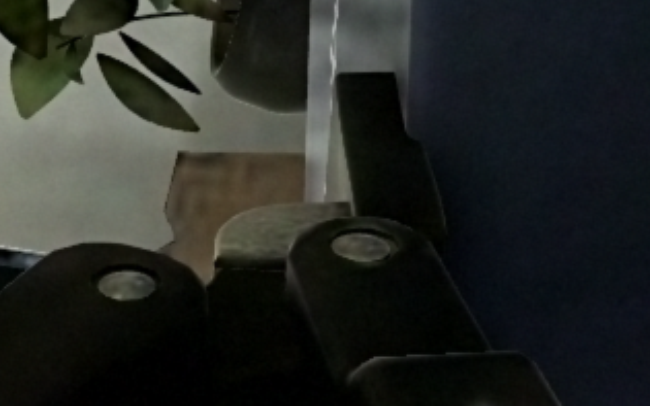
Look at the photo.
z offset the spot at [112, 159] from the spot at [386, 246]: 1352 mm
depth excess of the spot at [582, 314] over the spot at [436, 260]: 26 mm
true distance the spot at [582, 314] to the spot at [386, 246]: 31 mm
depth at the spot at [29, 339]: 110 mm
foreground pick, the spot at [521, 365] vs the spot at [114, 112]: the spot at [521, 365]
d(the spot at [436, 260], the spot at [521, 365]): 22 mm
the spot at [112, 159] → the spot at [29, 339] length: 1378 mm
